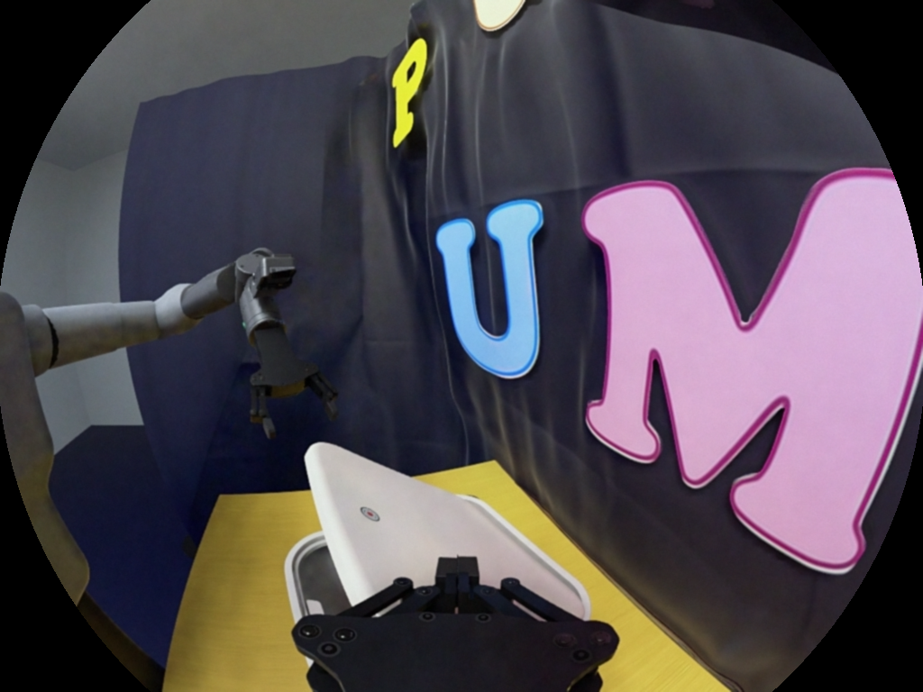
To land the fingertips on pixel (662, 176), translate the gripper 18.3 cm to the right, 26.3 cm up and 6.6 cm forward.
To bring the jaws onto pixel (632, 74) vertically in the wrist view, the gripper should travel 37.8 cm up.
The side of the gripper that pixel (632, 74) is on is the right.
